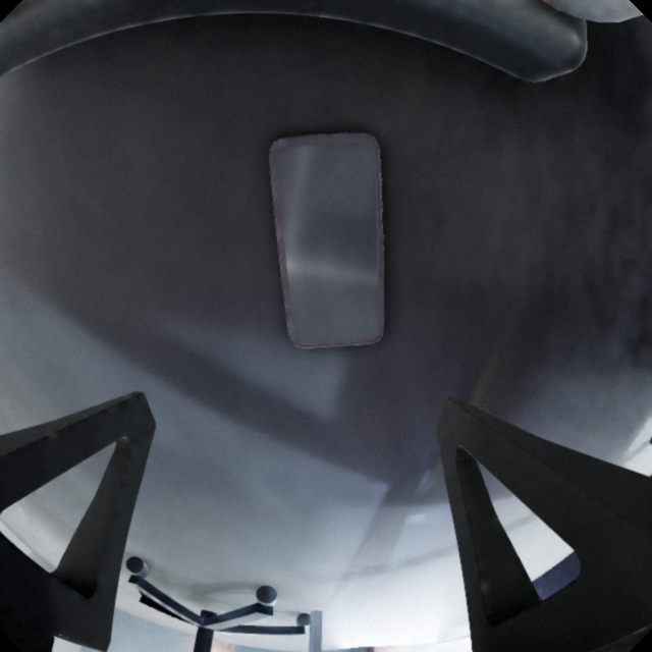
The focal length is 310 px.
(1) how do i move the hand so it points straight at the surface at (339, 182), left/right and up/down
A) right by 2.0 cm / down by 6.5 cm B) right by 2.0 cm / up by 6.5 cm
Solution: B)
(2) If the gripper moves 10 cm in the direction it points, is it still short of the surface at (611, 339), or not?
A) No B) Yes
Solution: B)
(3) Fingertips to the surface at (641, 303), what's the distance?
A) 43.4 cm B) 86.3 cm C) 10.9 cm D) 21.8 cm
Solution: A)
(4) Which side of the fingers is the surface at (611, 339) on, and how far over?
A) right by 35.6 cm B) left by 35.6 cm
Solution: A)
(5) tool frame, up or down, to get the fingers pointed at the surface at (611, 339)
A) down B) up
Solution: A)
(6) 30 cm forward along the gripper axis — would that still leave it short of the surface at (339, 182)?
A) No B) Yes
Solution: A)
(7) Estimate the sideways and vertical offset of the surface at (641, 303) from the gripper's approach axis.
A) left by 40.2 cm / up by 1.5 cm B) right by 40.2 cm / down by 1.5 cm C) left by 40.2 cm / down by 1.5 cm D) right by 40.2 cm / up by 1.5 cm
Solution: B)
